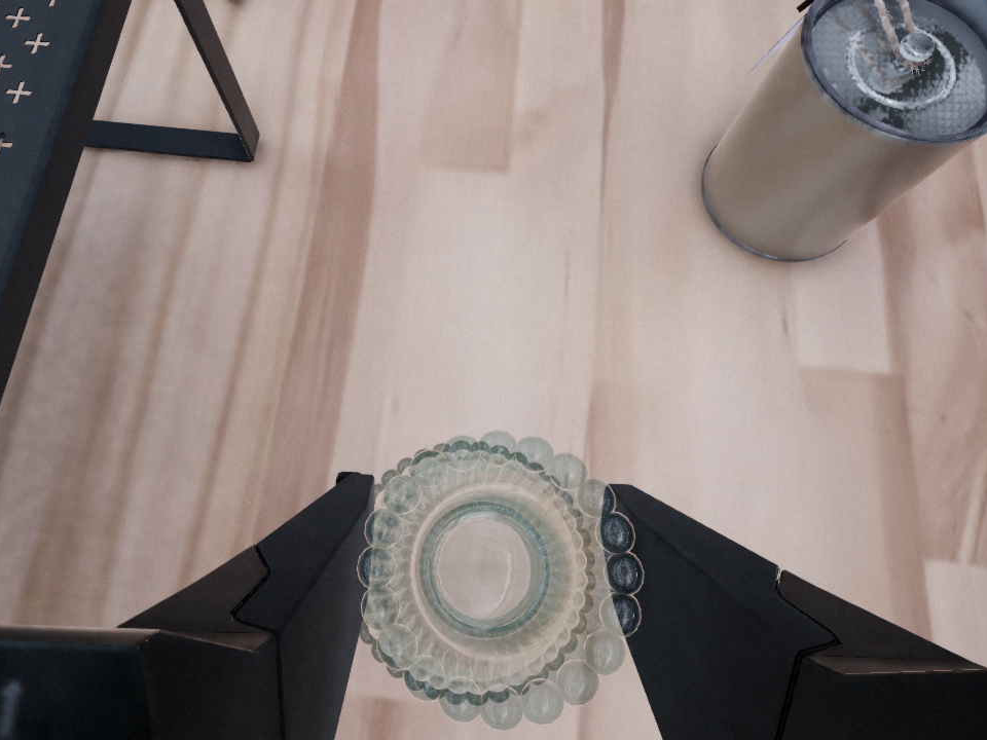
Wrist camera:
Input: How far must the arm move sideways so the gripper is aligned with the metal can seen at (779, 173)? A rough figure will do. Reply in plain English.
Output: 13 cm to the right, approximately.
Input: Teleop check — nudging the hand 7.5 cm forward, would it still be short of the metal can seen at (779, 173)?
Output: yes
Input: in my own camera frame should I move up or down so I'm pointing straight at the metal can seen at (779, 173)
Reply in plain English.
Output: Camera frame says up.
